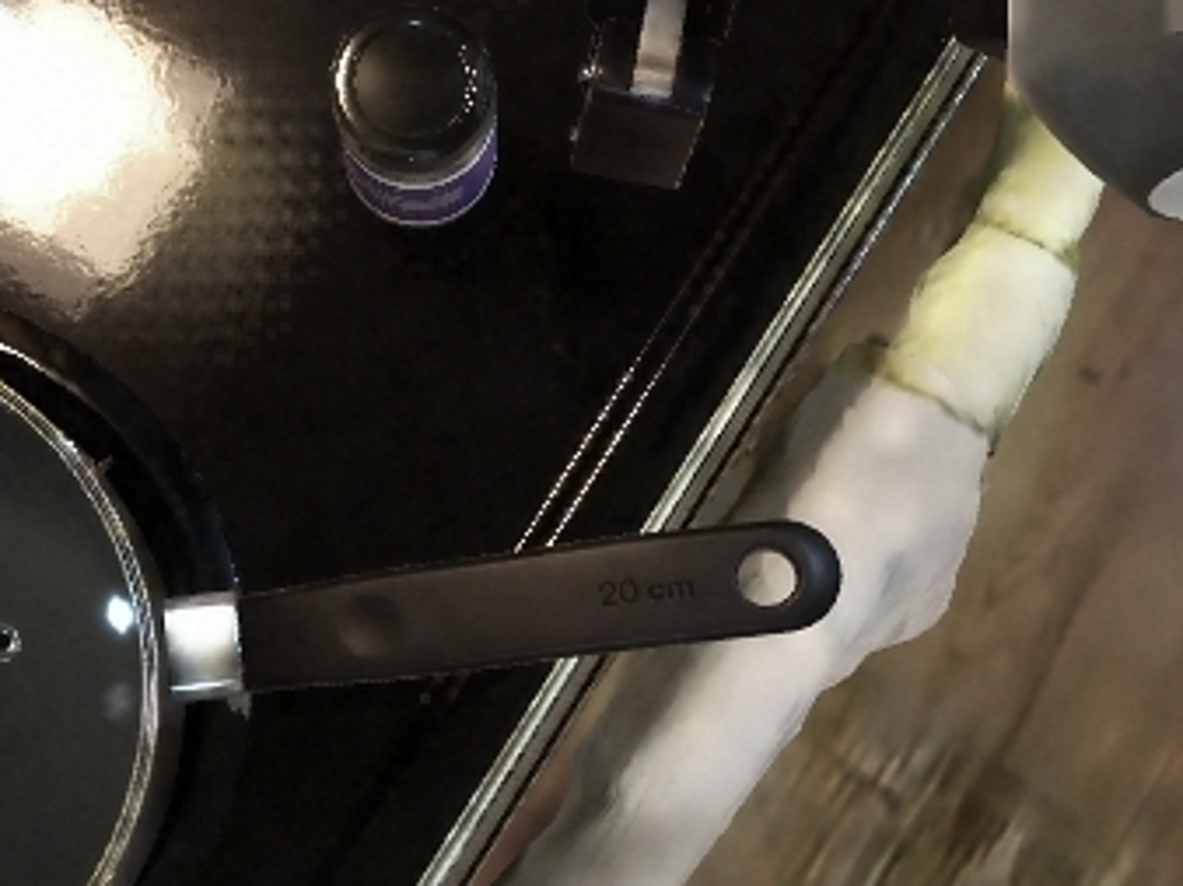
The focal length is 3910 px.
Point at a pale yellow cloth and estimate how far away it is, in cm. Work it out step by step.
Pixel: (1009, 309)
Endpoints: (950, 248), (1070, 302)
Size in pixels = sqrt((1070 - 950)^2 + (302 - 248)^2) = 132 px
Actual size ≈ 4.2 cm
Depth = focal length * actual size / size in pixels = 3910 * 4.2 / 132 = 124.4 cm
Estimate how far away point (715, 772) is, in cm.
121.3
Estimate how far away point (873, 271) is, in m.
2.095
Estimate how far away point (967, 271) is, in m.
1.237
